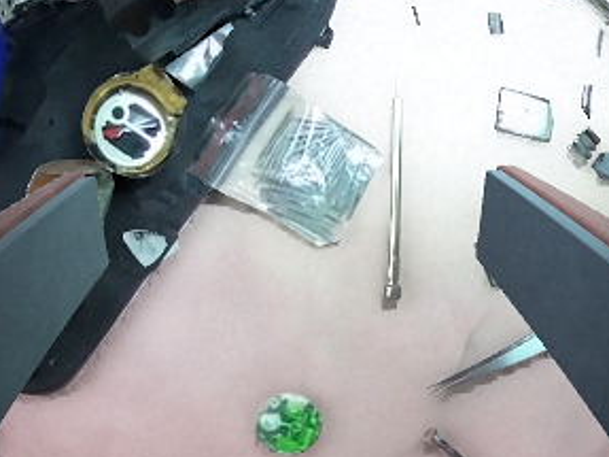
Question: Is the thin pin punch at (397, 107) located at the right of the gripper, in this picture? True or false?
Answer: true

Question: With respect to the gripper, is point (98, 168) located on the left or on the right?
Answer: left

Question: How far away along the pointing direction is the thin pin punch at (397, 107) from the gripper fingertips?
Answer: 82 mm

Question: Tell me the along-axis distance from the gripper's tips to point (98, 168).
Answer: 64 mm

Question: From the wrist camera's point of view, how high or low is the thin pin punch at (397, 107) relative to the gripper's aim?
Answer: up 10 mm

